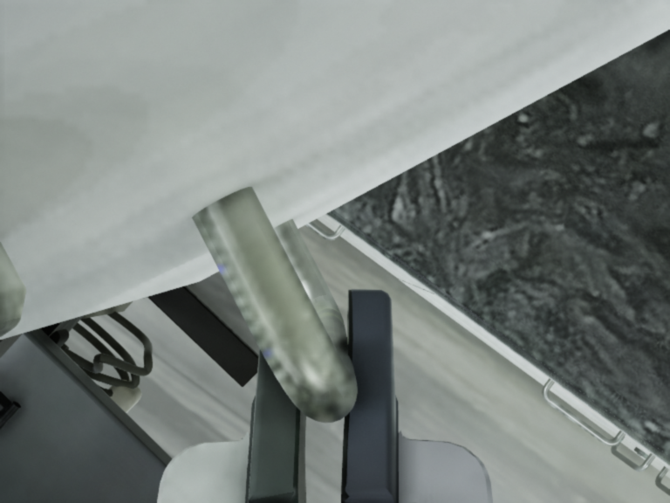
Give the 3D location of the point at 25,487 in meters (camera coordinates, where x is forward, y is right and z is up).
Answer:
(0.536, -0.226, -0.172)

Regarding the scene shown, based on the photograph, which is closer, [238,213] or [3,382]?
[238,213]

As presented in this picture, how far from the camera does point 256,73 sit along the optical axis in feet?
0.129

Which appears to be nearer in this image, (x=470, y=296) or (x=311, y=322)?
(x=311, y=322)

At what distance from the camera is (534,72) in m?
0.136

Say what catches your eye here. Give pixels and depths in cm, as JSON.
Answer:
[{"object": "drawer", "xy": [557, 407], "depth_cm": 84.6}]

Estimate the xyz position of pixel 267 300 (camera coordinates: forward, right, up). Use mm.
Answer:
(80, -7, -5)

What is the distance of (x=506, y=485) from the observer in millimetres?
1595

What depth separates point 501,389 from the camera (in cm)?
159.4

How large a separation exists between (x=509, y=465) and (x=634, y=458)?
0.898 ft

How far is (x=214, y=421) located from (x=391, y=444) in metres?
1.555

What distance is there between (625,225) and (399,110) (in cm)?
68.9

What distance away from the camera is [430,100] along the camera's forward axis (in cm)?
9.3

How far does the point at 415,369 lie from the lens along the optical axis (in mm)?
1593

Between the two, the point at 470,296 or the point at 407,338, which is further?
the point at 407,338

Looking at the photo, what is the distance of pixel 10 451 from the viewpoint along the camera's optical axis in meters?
0.536

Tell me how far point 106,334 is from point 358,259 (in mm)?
915

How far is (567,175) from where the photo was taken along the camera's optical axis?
0.717 meters
